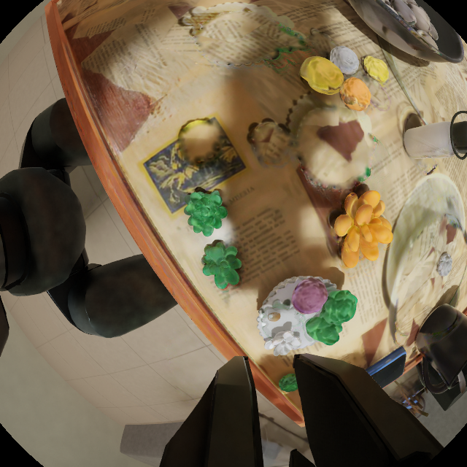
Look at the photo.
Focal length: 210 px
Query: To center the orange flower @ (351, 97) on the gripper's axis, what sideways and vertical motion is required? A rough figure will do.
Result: Right: 0.07 m; up: 0.14 m.
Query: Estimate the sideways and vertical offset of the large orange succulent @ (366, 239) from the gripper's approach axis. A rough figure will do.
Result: Right: 0.08 m; up: 0.04 m.
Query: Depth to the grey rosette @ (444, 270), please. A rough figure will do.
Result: About 0.14 m.
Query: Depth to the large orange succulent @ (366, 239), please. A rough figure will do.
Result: About 0.12 m.
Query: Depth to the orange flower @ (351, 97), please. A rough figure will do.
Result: About 0.11 m.
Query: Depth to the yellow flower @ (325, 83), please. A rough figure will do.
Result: About 0.11 m.
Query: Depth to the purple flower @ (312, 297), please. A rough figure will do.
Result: About 0.12 m.
